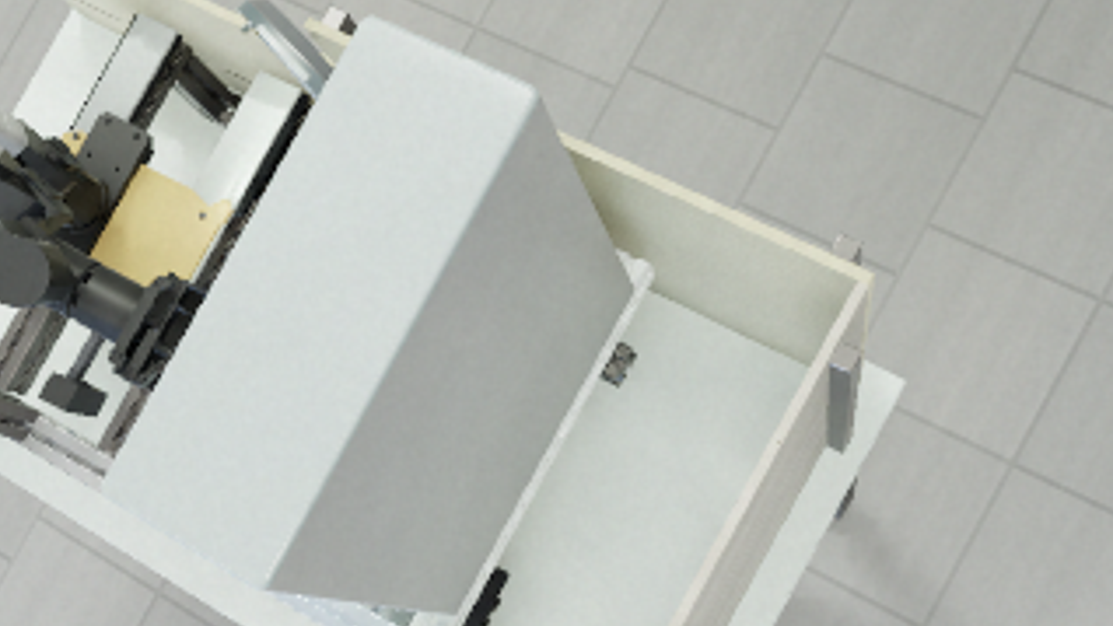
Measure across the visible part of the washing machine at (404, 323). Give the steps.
Physical size ≈ 37.3 cm
Opposite edges: (255, 590), (535, 91)
Apparent size = sqrt((535 - 255)^2 + (590 - 91)^2) = 572 px
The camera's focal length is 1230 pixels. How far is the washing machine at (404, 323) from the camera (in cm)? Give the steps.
Distance from the camera = focal length * physical size / apparent size = 1230 * 37.3 / 572 = 80.2 cm
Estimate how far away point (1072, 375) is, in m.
1.99
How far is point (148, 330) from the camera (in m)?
1.05
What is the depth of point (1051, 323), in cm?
201.1
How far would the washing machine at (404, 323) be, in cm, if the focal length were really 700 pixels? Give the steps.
Distance from the camera = focal length * physical size / apparent size = 700 * 37.3 / 572 = 45.6 cm
